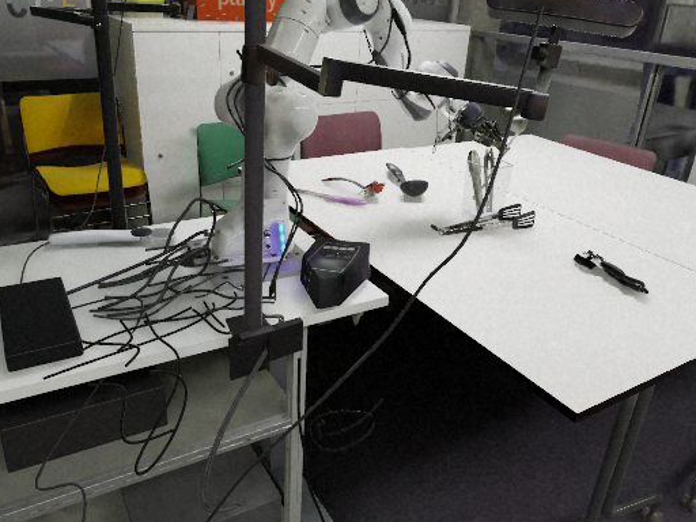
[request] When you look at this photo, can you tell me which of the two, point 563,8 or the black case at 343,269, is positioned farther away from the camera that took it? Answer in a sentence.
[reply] It's the black case at 343,269.
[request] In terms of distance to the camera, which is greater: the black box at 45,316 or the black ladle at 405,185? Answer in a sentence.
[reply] The black ladle, it's more distant.
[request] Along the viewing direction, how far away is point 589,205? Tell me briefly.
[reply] About 1.99 m from the camera.
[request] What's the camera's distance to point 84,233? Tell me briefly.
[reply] Approximately 1.44 m.
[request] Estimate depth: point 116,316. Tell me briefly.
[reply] 1.15 m, roughly.
